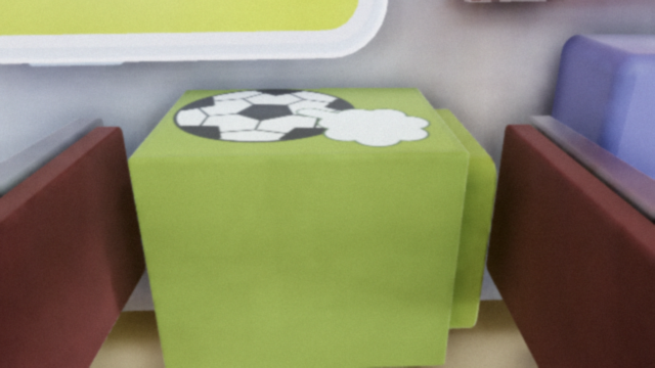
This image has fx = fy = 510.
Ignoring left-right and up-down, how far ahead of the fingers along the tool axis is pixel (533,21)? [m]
0.017 m
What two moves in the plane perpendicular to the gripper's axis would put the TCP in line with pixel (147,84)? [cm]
2.7 cm to the left, 1.4 cm up
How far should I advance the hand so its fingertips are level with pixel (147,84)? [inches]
0.6 in
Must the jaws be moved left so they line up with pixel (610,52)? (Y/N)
N
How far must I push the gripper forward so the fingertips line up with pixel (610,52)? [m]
0.005 m
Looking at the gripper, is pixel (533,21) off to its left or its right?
Right
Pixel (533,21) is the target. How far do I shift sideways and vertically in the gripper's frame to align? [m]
0.035 m to the right, 0.023 m up
